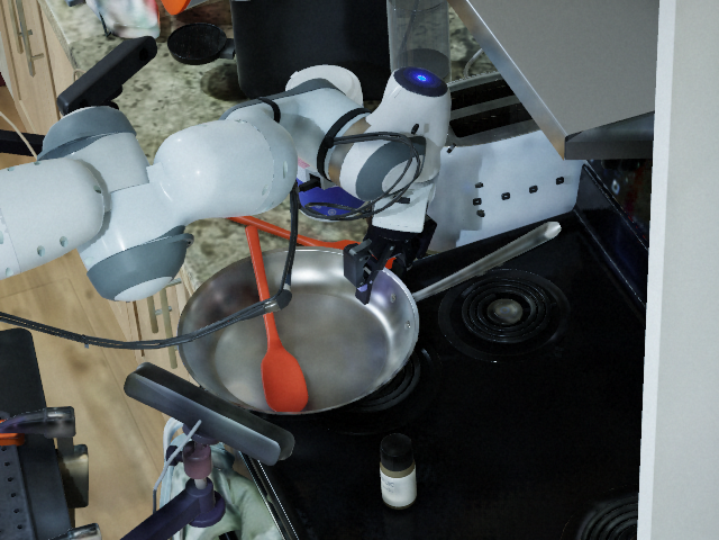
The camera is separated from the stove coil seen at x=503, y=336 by 3.07 m.
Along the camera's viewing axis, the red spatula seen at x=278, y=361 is 3.02 m out.
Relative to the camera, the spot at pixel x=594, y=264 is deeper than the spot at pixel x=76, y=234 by 0.70 m.
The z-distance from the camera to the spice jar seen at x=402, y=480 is 2.84 m.
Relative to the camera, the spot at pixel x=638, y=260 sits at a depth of 3.08 m.
